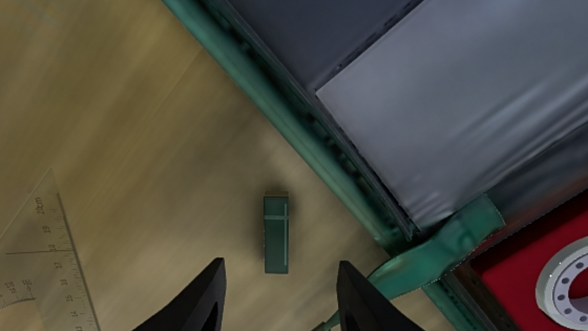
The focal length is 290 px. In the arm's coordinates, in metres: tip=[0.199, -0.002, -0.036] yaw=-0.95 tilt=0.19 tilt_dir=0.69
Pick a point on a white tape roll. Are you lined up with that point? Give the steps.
White tape roll: at (547, 293)
Spot straight below the gripper: (282, 237)
Offset right in the picture ≈ 0.112 m
Offset up in the picture ≈ -0.019 m
Picture right, in the arm's axes = (cos(yaw), sin(yaw)) = (cos(-0.95), sin(-0.95)) = (0.582, -0.813)
Picture up, in the arm's axes = (-sin(yaw), cos(yaw)) = (0.813, 0.582)
Move = offset right * picture right + offset up * picture up = 0.112 * (0.582, -0.813) + (-0.019) * (0.813, 0.582) = (0.050, -0.102) m
New position = tip + move = (0.199, -0.002) + (0.050, -0.102) = (0.249, -0.104) m
Length of the move = sqrt(0.050^2 + (-0.102)^2) = 0.114 m
Lined up (within 0.02 m)? 0.114 >= 0.02, so no
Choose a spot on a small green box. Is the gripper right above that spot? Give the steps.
Small green box: at (271, 208)
Spot straight below the gripper: (282, 237)
Offset right in the picture ≈ -0.005 m
Offset up in the picture ≈ 0.013 m
Picture right, in the arm's axes = (cos(yaw), sin(yaw)) = (cos(-0.95), sin(-0.95)) = (0.582, -0.813)
Picture up, in the arm's axes = (-sin(yaw), cos(yaw)) = (0.813, 0.582)
Move = offset right * picture right + offset up * picture up = -0.005 * (0.582, -0.813) + 0.013 * (0.813, 0.582) = (0.008, 0.012) m
New position = tip + move = (0.199, -0.002) + (0.008, 0.012) = (0.207, 0.010) m
Length of the move = sqrt(0.008^2 + 0.012^2) = 0.014 m
Lined up (within 0.02 m)? 0.014 < 0.02, so yes
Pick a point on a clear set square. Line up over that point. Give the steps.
Clear set square: at (59, 277)
Spot straight below the gripper: (282, 237)
Offset right in the picture ≈ -0.115 m
Offset up in the picture ≈ -0.030 m
Picture right, in the arm's axes = (cos(yaw), sin(yaw)) = (cos(-0.95), sin(-0.95)) = (0.582, -0.813)
Picture up, in the arm's axes = (-sin(yaw), cos(yaw)) = (0.813, 0.582)
Move = offset right * picture right + offset up * picture up = -0.115 * (0.582, -0.813) + (-0.030) * (0.813, 0.582) = (-0.091, 0.076) m
New position = tip + move = (0.199, -0.002) + (-0.091, 0.076) = (0.108, 0.074) m
Length of the move = sqrt((-0.091)^2 + 0.076^2) = 0.119 m
Lined up before the move (within 0.02 m)? 0.119 >= 0.02, so no
